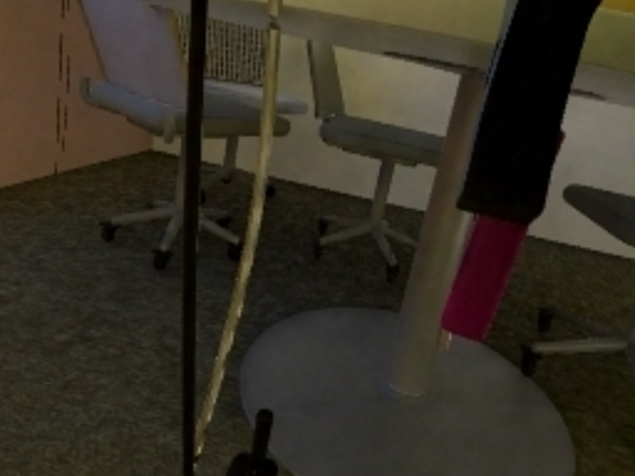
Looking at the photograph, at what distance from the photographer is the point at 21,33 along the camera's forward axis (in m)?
1.75

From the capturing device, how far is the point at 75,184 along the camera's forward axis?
203.5 centimetres

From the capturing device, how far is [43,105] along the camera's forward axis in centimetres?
193.5

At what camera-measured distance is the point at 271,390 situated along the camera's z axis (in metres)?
1.06

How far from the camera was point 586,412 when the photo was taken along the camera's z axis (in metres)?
1.19

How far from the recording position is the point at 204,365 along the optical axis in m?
1.12

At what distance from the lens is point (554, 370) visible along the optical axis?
52.75 inches

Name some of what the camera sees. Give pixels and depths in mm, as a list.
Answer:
- chair (326, 90): 1816 mm

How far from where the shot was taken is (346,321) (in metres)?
1.37
